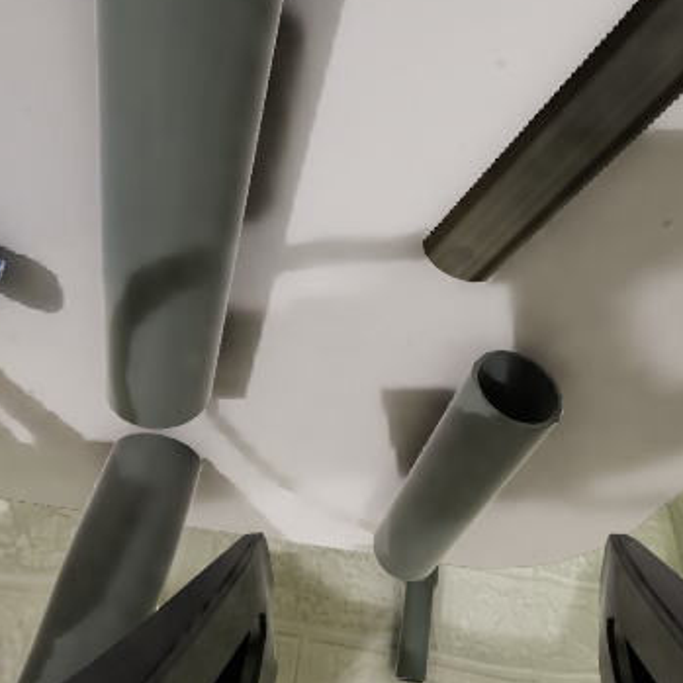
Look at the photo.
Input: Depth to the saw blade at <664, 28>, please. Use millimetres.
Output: 101 mm
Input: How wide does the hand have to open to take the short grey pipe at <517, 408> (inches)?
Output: 1.0 in
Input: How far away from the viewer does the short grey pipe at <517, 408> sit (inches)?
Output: 6.8 in
